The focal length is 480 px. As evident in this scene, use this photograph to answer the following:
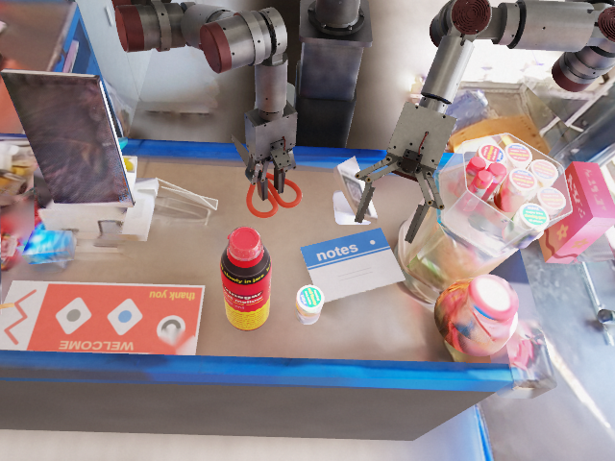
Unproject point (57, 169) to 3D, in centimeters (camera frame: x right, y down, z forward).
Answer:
(-45.7, -11.1, 87.1)

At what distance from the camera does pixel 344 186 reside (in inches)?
39.02

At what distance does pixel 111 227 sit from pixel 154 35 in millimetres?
387

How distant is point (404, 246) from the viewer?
103.6cm

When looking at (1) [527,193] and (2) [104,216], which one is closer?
(1) [527,193]

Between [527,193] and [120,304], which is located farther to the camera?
[120,304]

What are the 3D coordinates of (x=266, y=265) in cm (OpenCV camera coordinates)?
(-6.4, 5.5, 75.2)

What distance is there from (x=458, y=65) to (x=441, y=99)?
5.2cm

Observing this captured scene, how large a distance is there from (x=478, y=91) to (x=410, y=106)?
1557mm

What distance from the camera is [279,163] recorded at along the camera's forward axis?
33.40 inches

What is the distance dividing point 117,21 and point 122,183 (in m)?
0.282

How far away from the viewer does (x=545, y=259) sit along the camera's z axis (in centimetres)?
200.2

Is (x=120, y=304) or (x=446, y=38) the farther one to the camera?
(x=120, y=304)

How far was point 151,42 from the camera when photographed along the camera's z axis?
0.816m

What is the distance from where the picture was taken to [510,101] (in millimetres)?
2088

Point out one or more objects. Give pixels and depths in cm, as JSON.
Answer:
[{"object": "chewing gum tub", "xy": [536, 216], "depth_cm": 79.9}, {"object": "jar", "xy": [494, 338], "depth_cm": 87.1}, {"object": "small blue box", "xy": [44, 243], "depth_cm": 94.0}]

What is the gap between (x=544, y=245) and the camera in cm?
201.5

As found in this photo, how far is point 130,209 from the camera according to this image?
1.016 m
